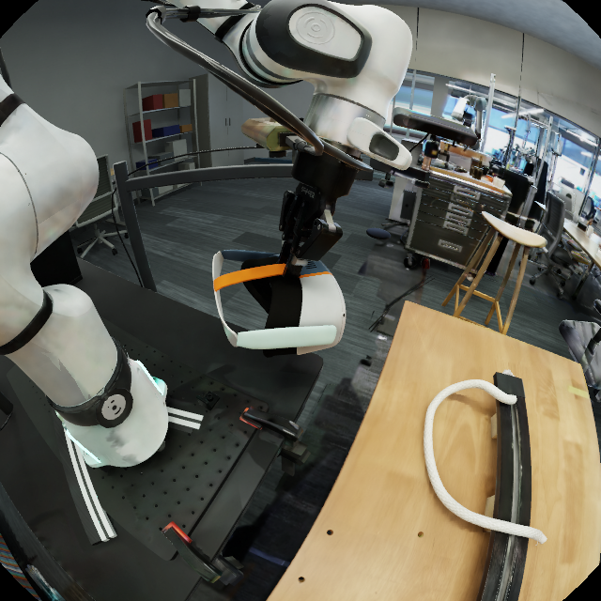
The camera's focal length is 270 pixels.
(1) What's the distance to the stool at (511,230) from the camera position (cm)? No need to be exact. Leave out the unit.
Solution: 112
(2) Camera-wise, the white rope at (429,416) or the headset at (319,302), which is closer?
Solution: headset
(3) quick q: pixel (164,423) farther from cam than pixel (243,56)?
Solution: Yes.
